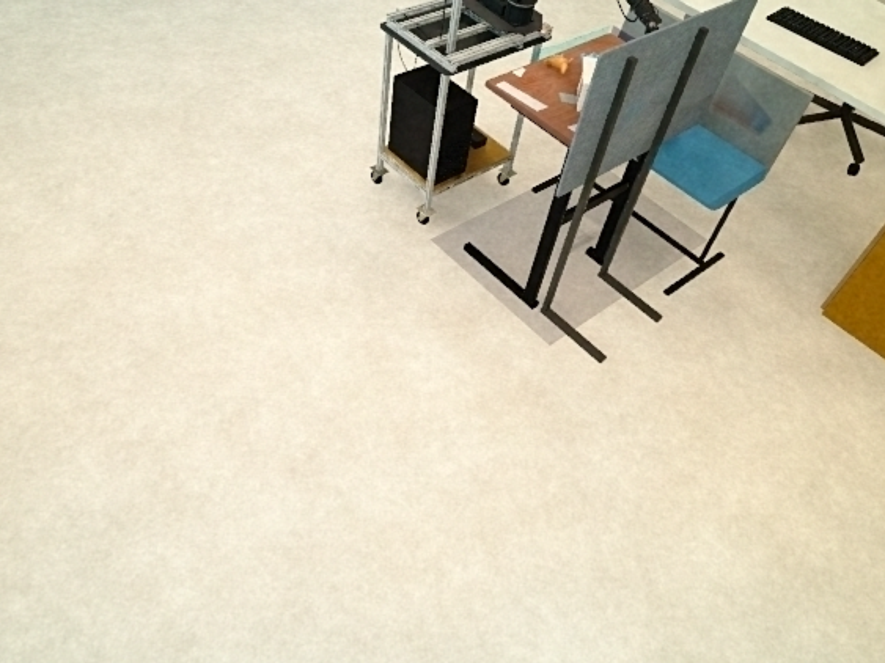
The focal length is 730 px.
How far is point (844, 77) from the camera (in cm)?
229.8
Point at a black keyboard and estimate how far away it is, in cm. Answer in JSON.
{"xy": [819, 36], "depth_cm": 241.7}
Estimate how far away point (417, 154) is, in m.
2.562
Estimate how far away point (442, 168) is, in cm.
254.3
